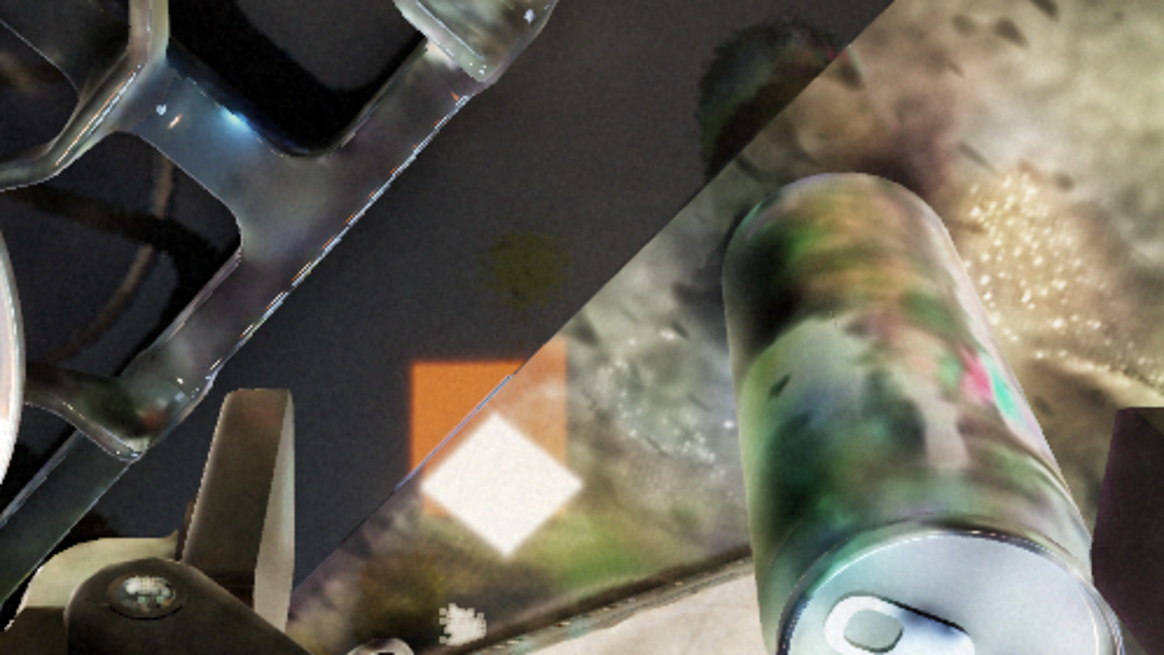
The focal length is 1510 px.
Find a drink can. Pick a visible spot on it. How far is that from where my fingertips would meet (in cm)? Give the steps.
Where the fingertips would meet: pixel (675, 422), depth ≈ 17.3 cm
Drink can: pixel (880, 462), depth ≈ 25.0 cm
Forward = object depth − fingertip depth = 25.0 − 17.3 = 7.7 cm
Right of the fingertips ≈ 4.6 cm
Down from the fingertips ≈ 1.8 cm
Total distance = √(forward² + right² + down²) = √(7.7² + 4.6² + 1.8²) = 9.1 cm
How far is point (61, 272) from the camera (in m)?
0.408
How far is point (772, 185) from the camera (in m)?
0.378
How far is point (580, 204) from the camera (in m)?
0.382
